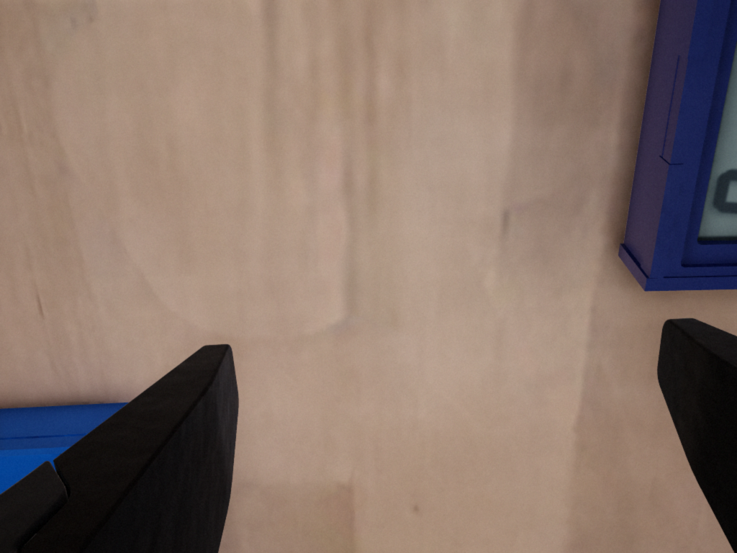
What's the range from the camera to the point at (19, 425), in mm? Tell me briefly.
The camera is 151 mm from the point at (19, 425).
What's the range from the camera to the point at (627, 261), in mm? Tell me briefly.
The camera is 139 mm from the point at (627, 261).
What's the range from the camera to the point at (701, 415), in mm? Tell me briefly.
The camera is 98 mm from the point at (701, 415).
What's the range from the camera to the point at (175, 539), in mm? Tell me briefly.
The camera is 82 mm from the point at (175, 539).
